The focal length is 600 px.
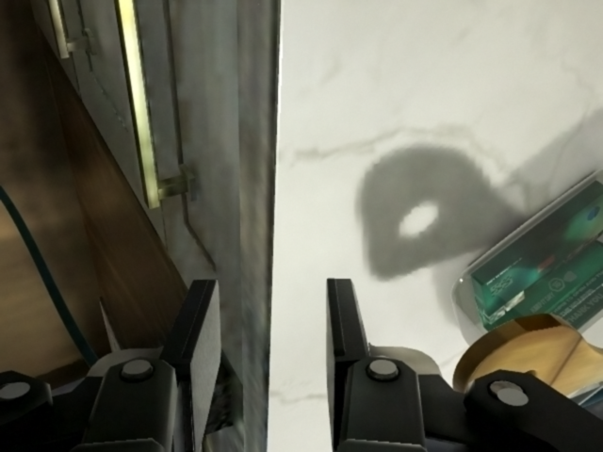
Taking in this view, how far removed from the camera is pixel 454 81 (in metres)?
0.235

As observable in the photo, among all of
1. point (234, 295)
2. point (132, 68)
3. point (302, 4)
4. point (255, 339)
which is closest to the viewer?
point (302, 4)

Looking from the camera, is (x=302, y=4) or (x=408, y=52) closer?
(x=302, y=4)

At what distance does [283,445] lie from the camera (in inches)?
13.71

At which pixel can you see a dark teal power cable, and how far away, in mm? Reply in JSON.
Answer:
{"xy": [56, 296], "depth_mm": 522}

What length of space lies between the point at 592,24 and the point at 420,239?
0.119m

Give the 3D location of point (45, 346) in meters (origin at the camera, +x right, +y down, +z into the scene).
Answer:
(-0.617, 0.290, 1.452)

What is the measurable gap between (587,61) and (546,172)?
6.2cm

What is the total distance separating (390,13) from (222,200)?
168mm

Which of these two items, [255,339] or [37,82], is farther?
[37,82]

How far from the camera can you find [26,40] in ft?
3.344

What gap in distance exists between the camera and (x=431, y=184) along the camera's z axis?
0.879 ft

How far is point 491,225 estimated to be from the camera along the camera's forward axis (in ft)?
1.039

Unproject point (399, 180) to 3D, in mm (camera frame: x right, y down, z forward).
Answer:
(41, -19, 255)

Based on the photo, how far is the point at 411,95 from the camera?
228 mm

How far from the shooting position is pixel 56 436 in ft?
0.297

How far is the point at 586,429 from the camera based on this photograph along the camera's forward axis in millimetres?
83

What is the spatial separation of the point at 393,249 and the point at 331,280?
5.96 inches
